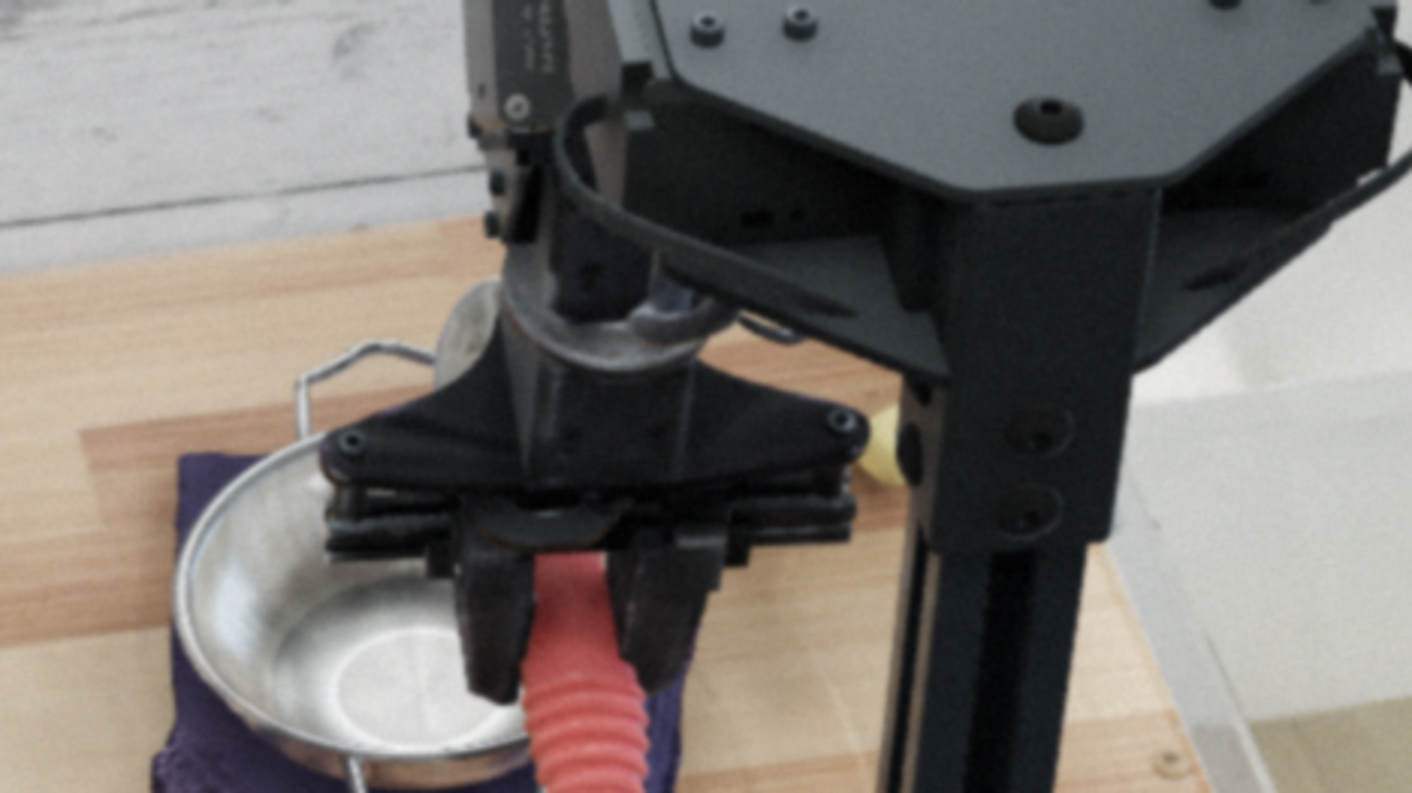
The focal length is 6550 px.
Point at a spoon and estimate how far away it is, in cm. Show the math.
Pixel: (565, 652)
Edge pixels: (522, 710), (643, 693)
Size in pixels = √((643 − 522)² + (710 − 693)²) = 122 px
Physical size ≈ 2.4 cm
Distance from the camera = focal length × physical size / size in pixels = 6550 × 2.4 / 122 = 128.9 cm
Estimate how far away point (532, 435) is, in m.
1.190
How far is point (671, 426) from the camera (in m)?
1.188
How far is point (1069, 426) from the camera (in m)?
0.847
